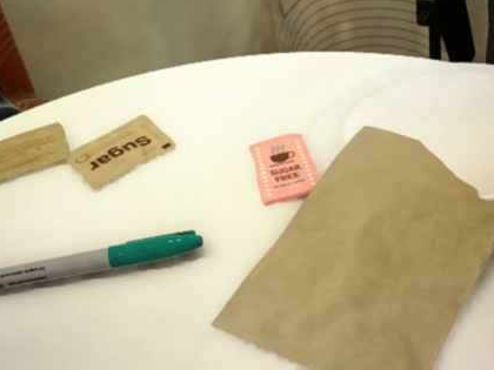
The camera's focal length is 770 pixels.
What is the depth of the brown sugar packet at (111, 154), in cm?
51.6
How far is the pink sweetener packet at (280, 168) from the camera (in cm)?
47.8
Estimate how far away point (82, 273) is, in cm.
41.2
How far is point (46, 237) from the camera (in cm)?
44.6
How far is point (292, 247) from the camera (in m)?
0.407
